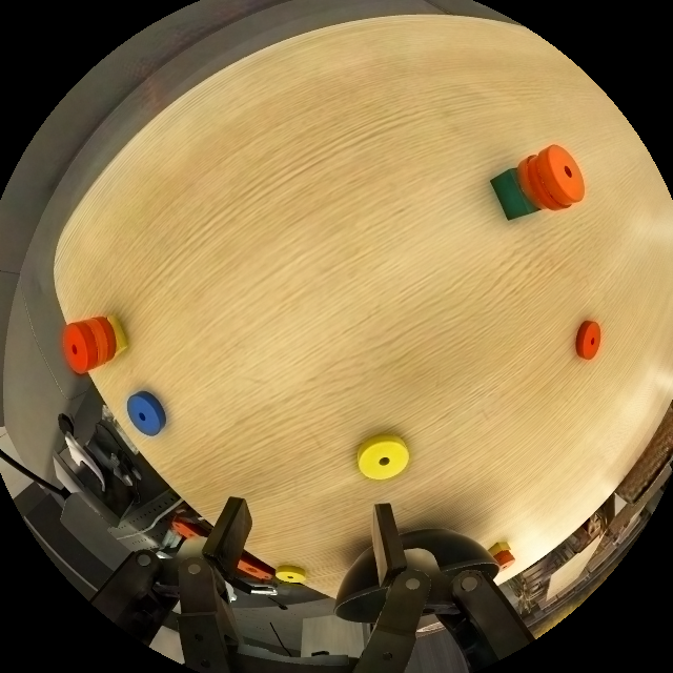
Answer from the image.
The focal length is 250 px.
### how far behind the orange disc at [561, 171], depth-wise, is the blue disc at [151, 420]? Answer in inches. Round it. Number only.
3

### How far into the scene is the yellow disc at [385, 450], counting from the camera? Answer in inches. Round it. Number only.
6

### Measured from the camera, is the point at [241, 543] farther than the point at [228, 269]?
no

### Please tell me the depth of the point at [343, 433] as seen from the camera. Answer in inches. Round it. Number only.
6

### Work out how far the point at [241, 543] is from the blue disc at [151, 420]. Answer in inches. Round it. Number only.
5

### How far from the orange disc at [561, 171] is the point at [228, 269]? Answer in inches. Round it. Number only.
8

